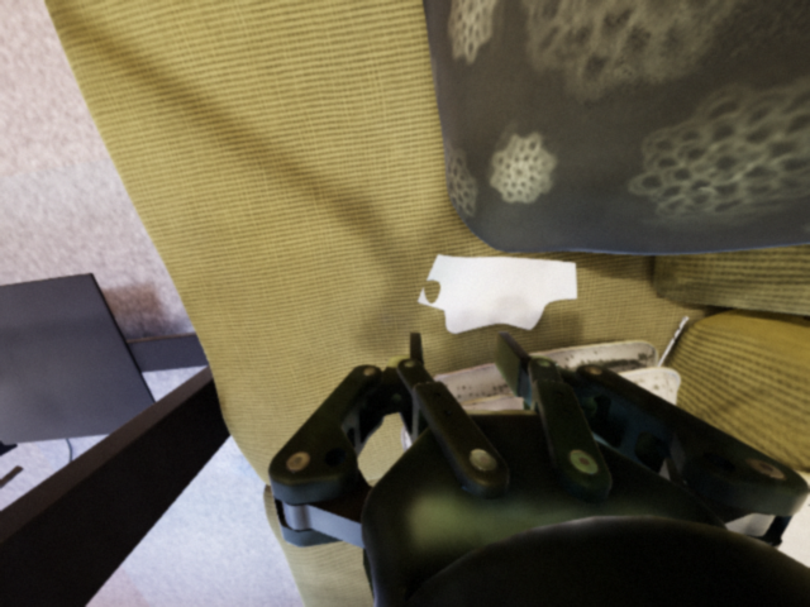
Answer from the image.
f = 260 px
To reach pixel (604,269), the hand has to go right.
The white paper sits 17 cm from the gripper's fingertips.
The left/right displacement of pixel (391,101) relative to the tool tip is 5 cm left.
To reach pixel (265,396), the hand has to go left.
Only counting the approach direction, pixel (604,269) is forward of the fingertip plane by 16 cm.
The along-axis distance from the fingertips to pixel (265,396) works out to 13 cm.
Ignoring sideways offset, pixel (391,101) is ahead of the fingertips along the tool axis by 15 cm.
